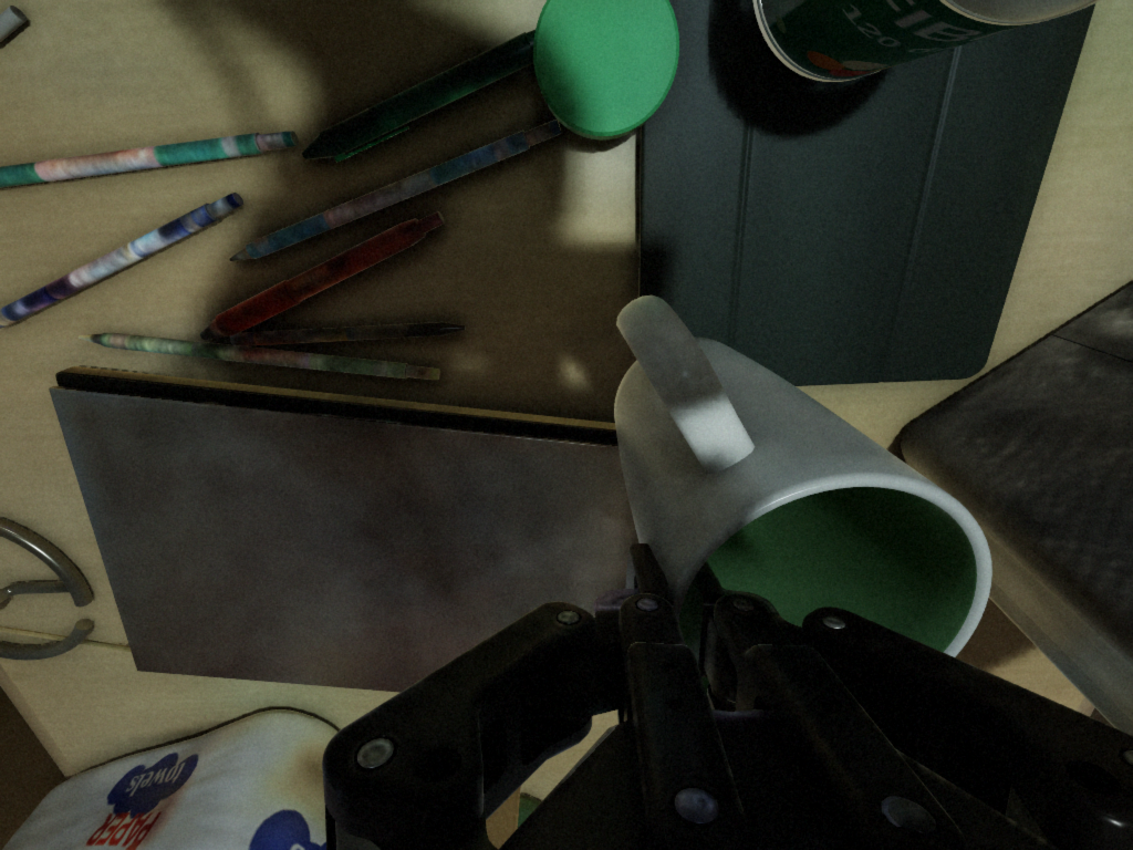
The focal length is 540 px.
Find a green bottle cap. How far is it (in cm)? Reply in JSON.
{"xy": [623, 70], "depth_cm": 22.3}
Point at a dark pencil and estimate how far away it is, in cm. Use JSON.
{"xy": [284, 339], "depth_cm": 30.1}
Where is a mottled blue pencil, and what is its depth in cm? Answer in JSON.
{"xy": [506, 145], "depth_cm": 25.8}
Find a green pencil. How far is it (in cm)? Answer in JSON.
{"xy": [203, 348], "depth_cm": 30.3}
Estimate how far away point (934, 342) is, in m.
0.294
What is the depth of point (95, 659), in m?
0.422
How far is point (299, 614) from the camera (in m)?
0.368
